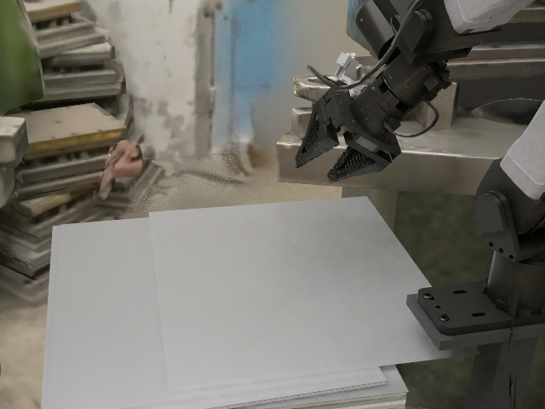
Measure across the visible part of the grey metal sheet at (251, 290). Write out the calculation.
Physical size ≈ 32.4 cm
Edge pixels: (158, 302), (420, 270)
Size in the image = √((420 - 158)² + (302 - 270)²) = 264 px
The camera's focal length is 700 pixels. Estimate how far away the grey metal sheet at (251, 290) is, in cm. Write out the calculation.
Distance from the camera = focal length · physical size / size in the image = 700 · 32.4 / 264 = 85.9 cm
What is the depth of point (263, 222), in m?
0.969
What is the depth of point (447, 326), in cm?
68.1
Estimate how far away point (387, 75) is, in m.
0.787
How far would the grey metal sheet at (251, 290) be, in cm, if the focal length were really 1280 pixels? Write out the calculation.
Distance from the camera = focal length · physical size / size in the image = 1280 · 32.4 / 264 = 157.1 cm
